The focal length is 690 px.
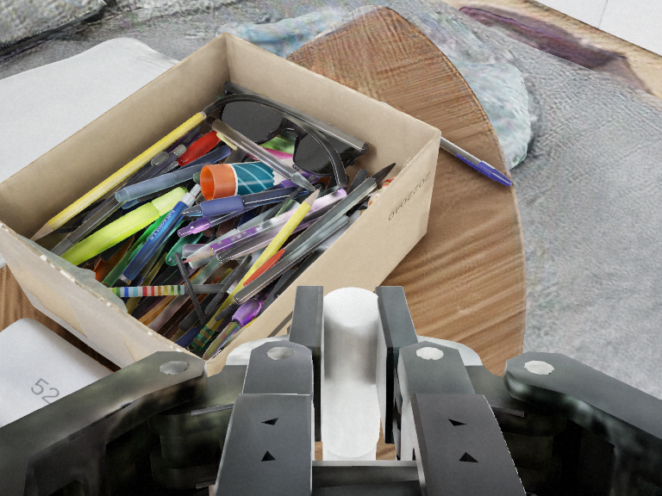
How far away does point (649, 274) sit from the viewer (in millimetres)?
1131

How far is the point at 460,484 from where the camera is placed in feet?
0.273

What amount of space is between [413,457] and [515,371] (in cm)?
2.8

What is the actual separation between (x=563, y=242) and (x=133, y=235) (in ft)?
2.803

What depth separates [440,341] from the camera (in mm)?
145

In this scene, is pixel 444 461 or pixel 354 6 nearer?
pixel 444 461

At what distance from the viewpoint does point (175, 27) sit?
60.51 inches

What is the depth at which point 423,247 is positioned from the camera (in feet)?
1.775

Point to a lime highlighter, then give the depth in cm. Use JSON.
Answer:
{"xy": [140, 216], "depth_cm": 49.0}

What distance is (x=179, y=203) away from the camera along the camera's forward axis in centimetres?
48.9

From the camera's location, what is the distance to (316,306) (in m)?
0.155

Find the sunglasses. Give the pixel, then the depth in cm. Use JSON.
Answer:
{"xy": [324, 140], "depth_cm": 50.9}

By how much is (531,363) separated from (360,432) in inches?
2.45

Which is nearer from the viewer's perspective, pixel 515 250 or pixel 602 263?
pixel 515 250

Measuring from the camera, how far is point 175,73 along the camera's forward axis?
1.693ft

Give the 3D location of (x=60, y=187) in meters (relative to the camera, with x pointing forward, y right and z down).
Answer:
(0.475, -0.186, -0.042)

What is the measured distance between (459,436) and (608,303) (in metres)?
1.074

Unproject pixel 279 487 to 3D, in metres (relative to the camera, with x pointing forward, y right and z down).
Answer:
(0.083, -0.006, 0.029)

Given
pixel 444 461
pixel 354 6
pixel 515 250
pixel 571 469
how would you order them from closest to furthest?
1. pixel 444 461
2. pixel 571 469
3. pixel 515 250
4. pixel 354 6
